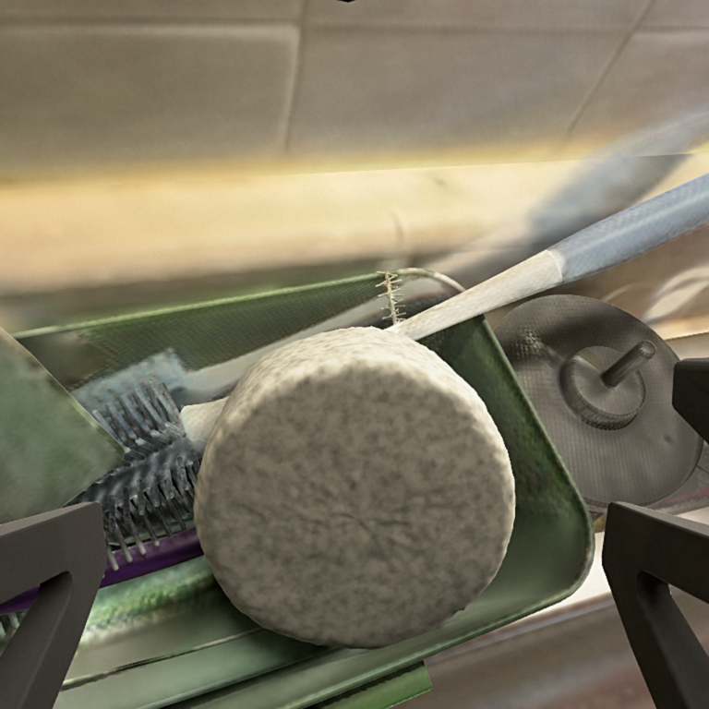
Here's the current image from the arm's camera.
(1) The thin straw brush @ 388,279: less than 40 cm from camera? (yes/no)
Solution: Yes
(2) Not the pixel distance, the real one: how far is the grey round sponge @ 307,455 from the blue long handled brush @ 626,236?
Solution: 11.5 cm
(3) How far from the point at 627,519 is the thin straw brush @ 388,279?
Solution: 10.4 cm
